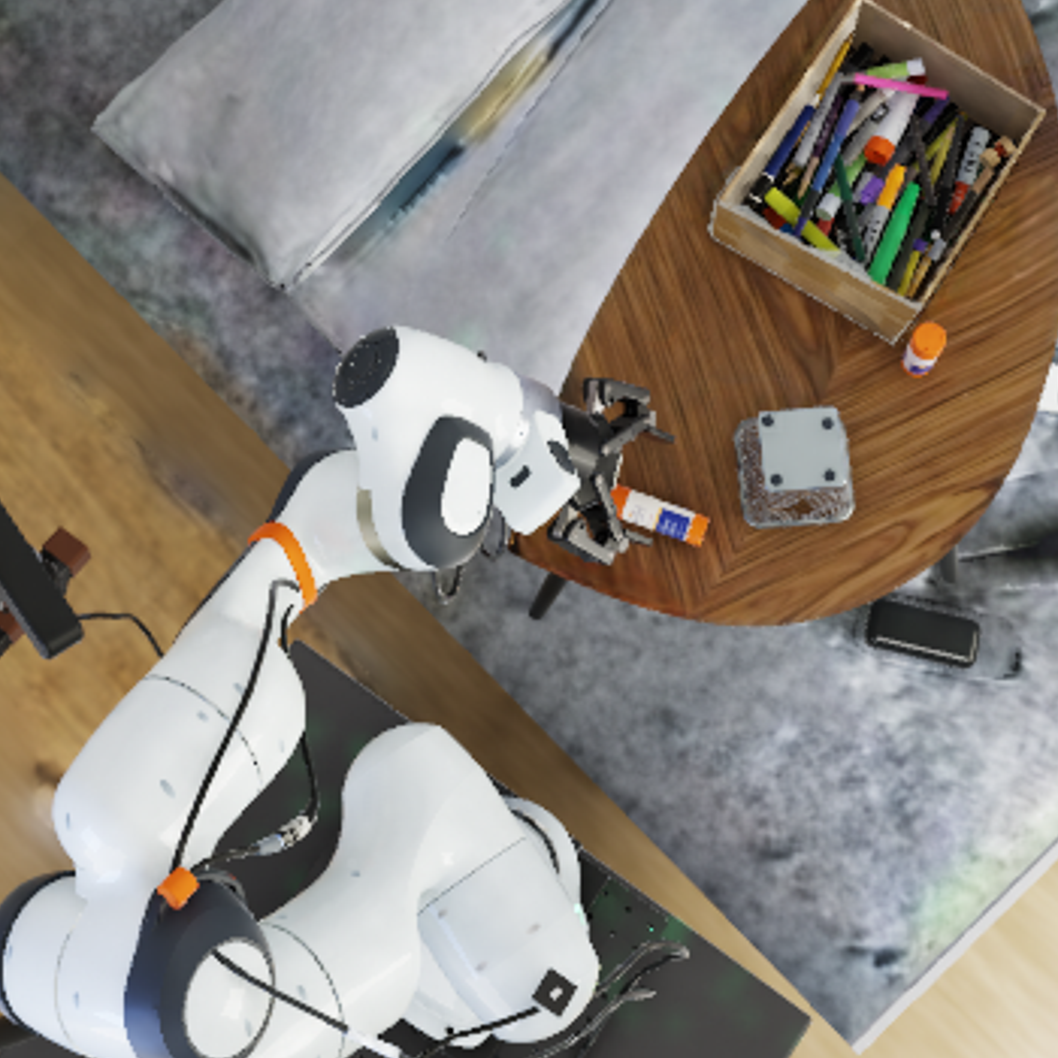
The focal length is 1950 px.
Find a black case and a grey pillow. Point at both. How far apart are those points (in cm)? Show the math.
Black case: at (935, 630), depth ≈ 215.5 cm
Grey pillow: at (321, 25), depth ≈ 225.0 cm
Difference across the image ≈ 96.6 cm
Depth difference = 225.0 - 215.5 = 9.5 cm
Distance = √(difference across the image² + depth difference²) = √(96.6² + 9.5²) = 97.1 cm
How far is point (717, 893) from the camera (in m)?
2.169
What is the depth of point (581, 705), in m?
2.217
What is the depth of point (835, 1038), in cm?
256.6
